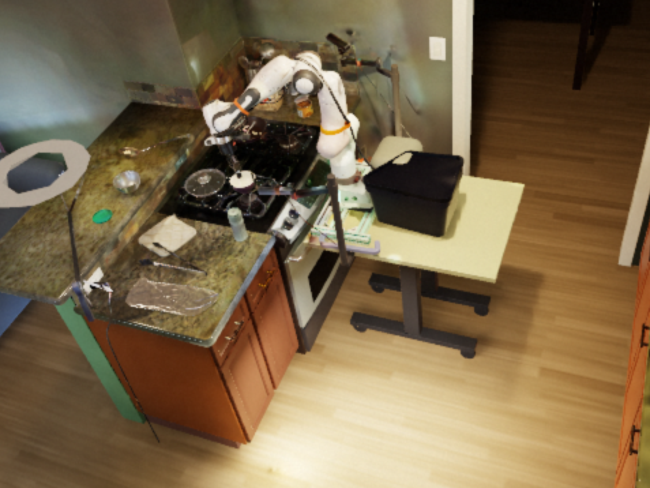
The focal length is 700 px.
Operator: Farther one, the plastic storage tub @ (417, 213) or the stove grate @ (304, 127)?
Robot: stove grate
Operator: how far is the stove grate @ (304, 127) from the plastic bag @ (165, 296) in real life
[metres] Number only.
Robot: 1.17
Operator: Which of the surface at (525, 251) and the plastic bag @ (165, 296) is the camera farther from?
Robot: surface at (525, 251)
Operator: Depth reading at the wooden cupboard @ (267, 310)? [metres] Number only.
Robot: 3.15
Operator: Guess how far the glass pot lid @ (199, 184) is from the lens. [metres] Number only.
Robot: 3.20
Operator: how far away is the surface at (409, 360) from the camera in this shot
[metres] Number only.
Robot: 3.58
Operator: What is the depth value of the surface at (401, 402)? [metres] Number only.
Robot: 3.41
